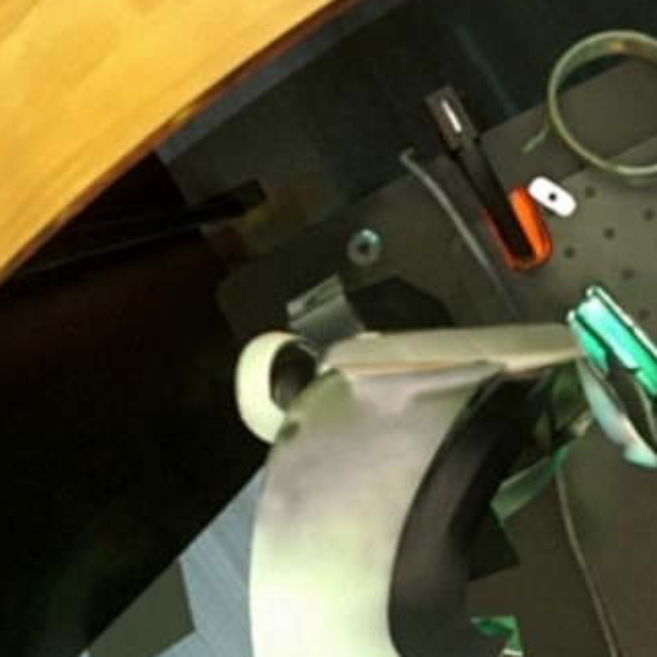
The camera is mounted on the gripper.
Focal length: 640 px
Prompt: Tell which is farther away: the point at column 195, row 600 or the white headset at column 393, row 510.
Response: The point at column 195, row 600

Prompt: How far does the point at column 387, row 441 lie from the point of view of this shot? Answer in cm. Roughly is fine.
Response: About 18 cm

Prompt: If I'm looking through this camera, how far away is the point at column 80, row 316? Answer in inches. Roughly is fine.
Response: About 35 in

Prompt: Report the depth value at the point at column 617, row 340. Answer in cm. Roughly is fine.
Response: About 32 cm

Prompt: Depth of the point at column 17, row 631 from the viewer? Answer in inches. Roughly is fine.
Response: About 21 in

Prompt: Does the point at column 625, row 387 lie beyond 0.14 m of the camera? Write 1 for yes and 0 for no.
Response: 1

